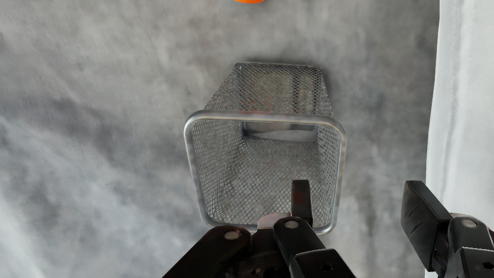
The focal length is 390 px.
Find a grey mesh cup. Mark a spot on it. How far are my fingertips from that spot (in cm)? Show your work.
Where the fingertips would meet: pixel (354, 200), depth ≈ 17.2 cm
Grey mesh cup: pixel (274, 102), depth ≈ 32.8 cm
Forward = object depth − fingertip depth = 32.8 − 17.2 = 15.6 cm
Right of the fingertips ≈ -4.6 cm
Down from the fingertips ≈ -7.7 cm
Distance = √(forward² + right² + down²) = √(15.6² + (-4.6)² + (-7.7)²) = 18.0 cm
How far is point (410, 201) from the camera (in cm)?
15.7
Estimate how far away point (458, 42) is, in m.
0.176
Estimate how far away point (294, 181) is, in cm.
16.3
